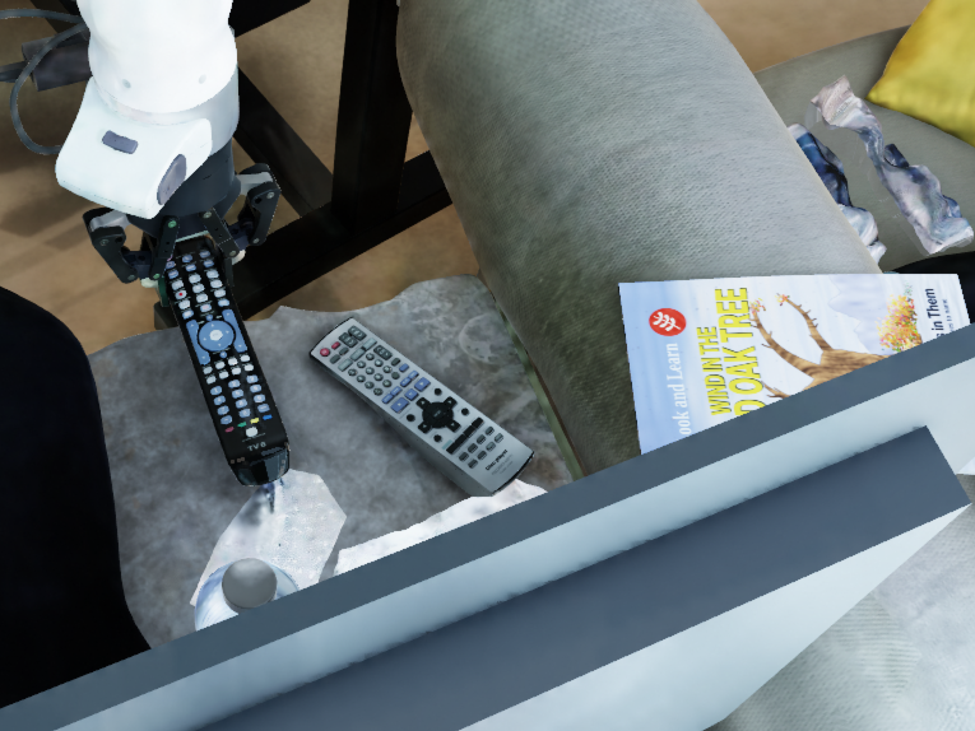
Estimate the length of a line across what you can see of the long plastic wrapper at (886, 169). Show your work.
Actual span ≈ 21.6 cm
Edges: (818, 93), (956, 246)
Span in pixels = √((956 - 818)² + (246 - 93)²) = 206 px
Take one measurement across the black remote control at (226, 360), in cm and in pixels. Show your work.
Actual span ≈ 4.7 cm
Edges: (195, 372), (254, 351)
Span in pixels = √((254 - 195)² + (372 - 351)²) = 63 px
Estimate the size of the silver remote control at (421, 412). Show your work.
Actual span ≈ 19.3 cm
Edges: (322, 338), (513, 481)
Span in pixels = √((513 - 322)² + (481 - 338)²) = 239 px
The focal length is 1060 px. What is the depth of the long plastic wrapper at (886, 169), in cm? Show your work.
Depth = focal length · actual span / span in pixels = 1060 · 21.6 / 206 = 111.1 cm
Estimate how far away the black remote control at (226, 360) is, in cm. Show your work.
Depth = focal length · actual span / span in pixels = 1060 · 4.7 / 63 = 79.1 cm
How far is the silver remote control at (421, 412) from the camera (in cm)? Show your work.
Depth = focal length · actual span / span in pixels = 1060 · 19.3 / 239 = 85.6 cm
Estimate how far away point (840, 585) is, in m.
0.400
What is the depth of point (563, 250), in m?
0.784
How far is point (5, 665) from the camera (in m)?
0.582
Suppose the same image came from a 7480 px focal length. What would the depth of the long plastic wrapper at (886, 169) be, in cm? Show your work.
Depth = focal length · actual span / span in pixels = 7480 · 21.6 / 206 = 784.3 cm
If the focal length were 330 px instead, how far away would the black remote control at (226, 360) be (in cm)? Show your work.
Depth = focal length · actual span / span in pixels = 330 · 4.7 / 63 = 24.6 cm
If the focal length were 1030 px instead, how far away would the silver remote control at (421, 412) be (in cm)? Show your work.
Depth = focal length · actual span / span in pixels = 1030 · 19.3 / 239 = 83.2 cm
